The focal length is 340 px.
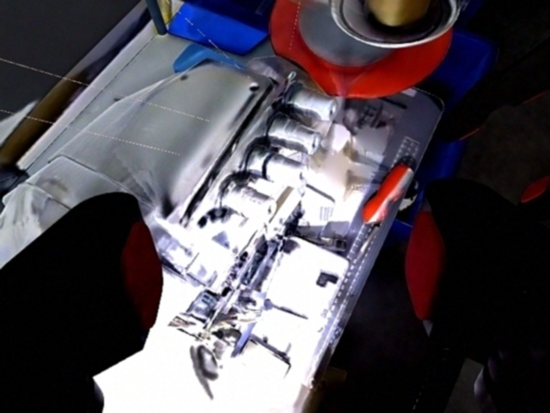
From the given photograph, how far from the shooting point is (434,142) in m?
1.050

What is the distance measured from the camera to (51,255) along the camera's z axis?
0.343 feet

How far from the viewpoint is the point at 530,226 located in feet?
0.342

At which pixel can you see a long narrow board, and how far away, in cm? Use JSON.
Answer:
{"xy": [123, 52], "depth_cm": 58.5}

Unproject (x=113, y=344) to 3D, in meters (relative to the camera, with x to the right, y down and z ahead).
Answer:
(-0.053, 0.045, 0.110)

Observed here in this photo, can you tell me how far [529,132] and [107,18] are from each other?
158.0cm

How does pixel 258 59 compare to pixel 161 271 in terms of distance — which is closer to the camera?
pixel 161 271

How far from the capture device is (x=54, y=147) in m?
0.521

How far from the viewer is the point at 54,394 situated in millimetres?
85

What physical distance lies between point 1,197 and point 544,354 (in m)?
0.628

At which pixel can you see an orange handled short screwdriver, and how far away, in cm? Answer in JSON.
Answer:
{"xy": [374, 205], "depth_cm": 46.1}

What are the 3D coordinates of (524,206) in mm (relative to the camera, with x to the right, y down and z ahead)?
(282, 0, 382)

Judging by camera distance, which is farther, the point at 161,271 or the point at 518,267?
the point at 161,271

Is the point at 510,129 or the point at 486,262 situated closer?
the point at 486,262

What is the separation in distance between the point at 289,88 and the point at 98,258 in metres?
0.235

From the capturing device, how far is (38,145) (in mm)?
520

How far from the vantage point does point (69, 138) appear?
527 mm

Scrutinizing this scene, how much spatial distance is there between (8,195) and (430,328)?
0.985ft

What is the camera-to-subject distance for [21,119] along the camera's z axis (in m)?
0.540
